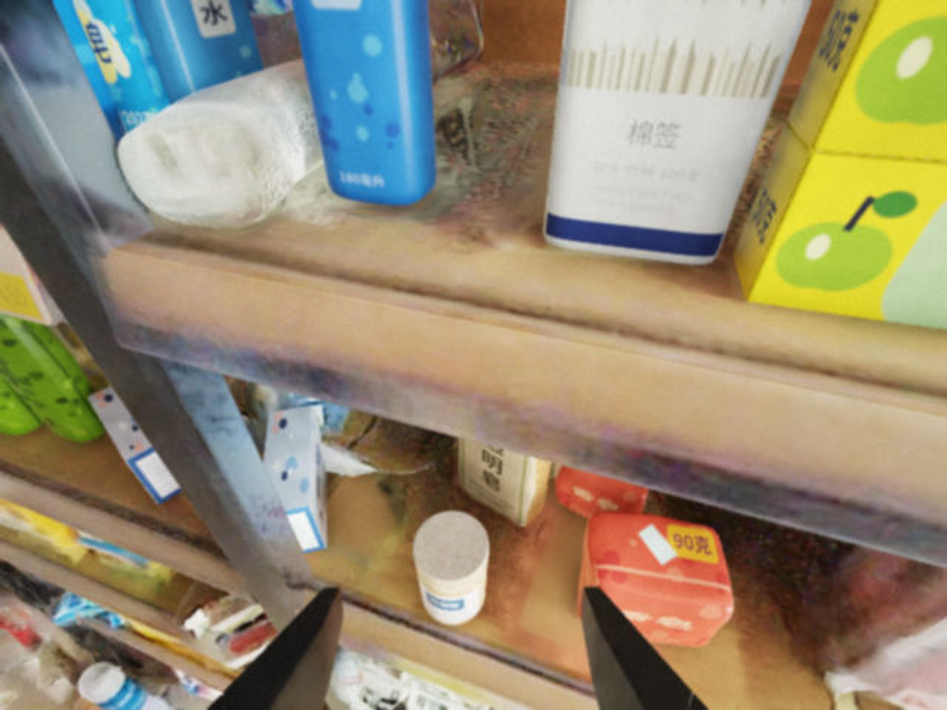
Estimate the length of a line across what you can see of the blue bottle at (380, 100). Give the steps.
True size ≈ 4.3 cm
Edges: (312, 104), (433, 98)
Size in the image = sqrt((433 - 312)^2 + (104 - 98)^2) = 121 px
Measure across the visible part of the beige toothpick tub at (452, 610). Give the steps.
True size ≈ 4.2 cm
Edges: (423, 600), (484, 594)
Size in the image = sqrt((484 - 423)^2 + (600 - 594)^2) = 61 px
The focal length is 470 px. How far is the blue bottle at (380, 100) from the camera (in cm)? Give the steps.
Depth = focal length * true size / size in the image = 470 * 4.3 / 121 = 16.7 cm
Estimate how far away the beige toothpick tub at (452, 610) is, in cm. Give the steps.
Depth = focal length * true size / size in the image = 470 * 4.2 / 61 = 32.4 cm
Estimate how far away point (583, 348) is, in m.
0.12
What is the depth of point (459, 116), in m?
0.29
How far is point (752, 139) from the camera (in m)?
0.13
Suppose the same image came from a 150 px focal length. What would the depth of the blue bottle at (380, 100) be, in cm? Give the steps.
Depth = focal length * true size / size in the image = 150 * 4.3 / 121 = 5.3 cm
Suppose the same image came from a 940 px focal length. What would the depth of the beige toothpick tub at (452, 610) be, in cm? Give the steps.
Depth = focal length * true size / size in the image = 940 * 4.2 / 61 = 64.7 cm
